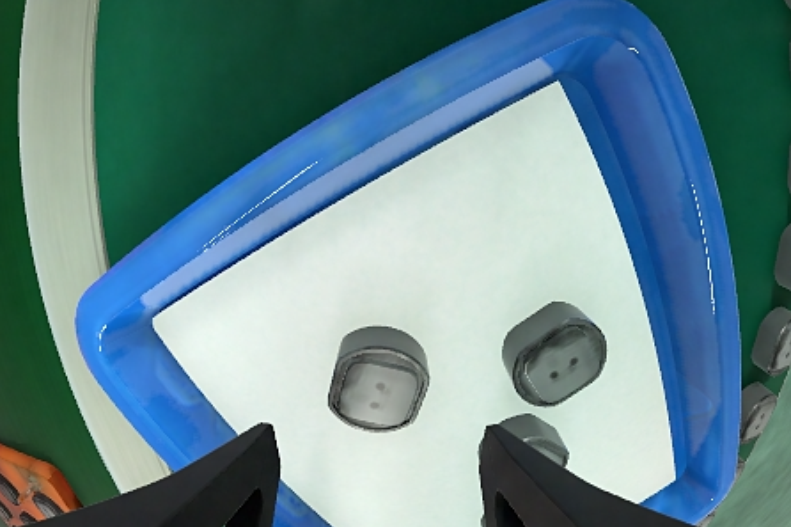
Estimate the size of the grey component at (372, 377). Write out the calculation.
Real size ≈ 2.4 cm
Opposite edges: (335, 368), (427, 391)
Apparent size = √((427 - 335)² + (391 - 368)²) = 95 px
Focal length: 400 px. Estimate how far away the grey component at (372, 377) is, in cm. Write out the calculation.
Distance = focal length × real size / apparent size = 400 × 2.4 / 95 = 10.1 cm
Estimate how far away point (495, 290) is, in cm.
10.3
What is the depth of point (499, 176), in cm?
9.6
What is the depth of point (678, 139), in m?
0.074
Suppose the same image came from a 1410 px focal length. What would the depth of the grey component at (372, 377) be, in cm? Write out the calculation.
Distance = focal length × real size / apparent size = 1410 × 2.4 / 95 = 35.6 cm
